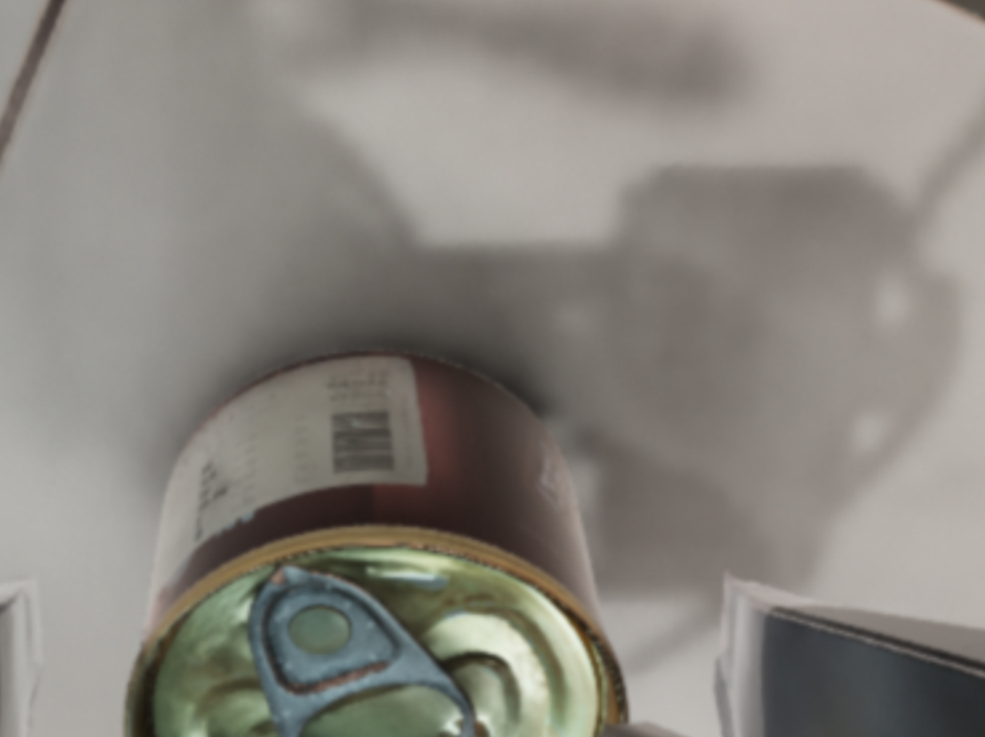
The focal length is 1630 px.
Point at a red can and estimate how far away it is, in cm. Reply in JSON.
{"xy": [291, 663], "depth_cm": 17.3}
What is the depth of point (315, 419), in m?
0.18
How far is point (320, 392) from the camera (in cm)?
18.7
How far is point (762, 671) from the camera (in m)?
0.17
